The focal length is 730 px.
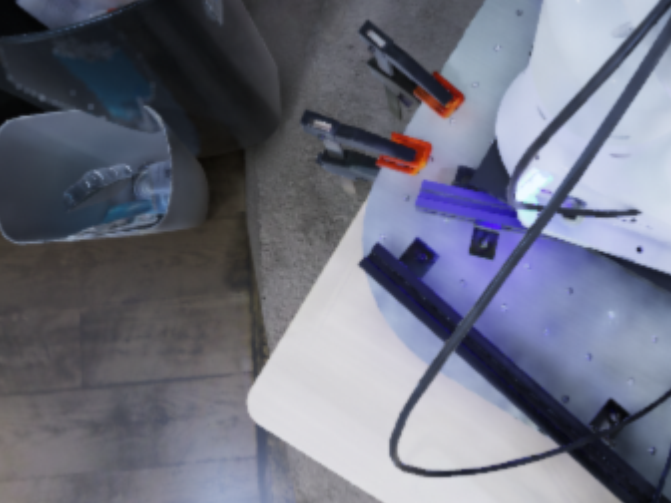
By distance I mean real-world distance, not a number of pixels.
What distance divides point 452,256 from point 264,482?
2.909ft

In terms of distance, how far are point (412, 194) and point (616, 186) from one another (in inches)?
7.58

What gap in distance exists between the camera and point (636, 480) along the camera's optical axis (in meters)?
0.542

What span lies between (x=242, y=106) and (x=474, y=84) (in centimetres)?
69.4

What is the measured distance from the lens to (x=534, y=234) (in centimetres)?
25.5

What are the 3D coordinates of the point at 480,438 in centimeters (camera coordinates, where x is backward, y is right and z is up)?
(-60.3, 12.3, -15.6)

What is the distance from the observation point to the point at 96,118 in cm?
121.8

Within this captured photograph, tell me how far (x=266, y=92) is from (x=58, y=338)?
0.615 meters

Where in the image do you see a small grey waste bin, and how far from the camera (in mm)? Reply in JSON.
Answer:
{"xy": [28, 162], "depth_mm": 1270}

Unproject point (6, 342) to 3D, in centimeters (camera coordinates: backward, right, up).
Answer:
(-148.8, -61.2, -17.0)

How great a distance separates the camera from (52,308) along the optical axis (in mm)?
1485

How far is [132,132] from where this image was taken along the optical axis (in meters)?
1.291

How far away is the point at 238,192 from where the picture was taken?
1.464 meters

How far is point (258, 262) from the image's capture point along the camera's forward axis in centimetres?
143.5

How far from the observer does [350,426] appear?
0.623m
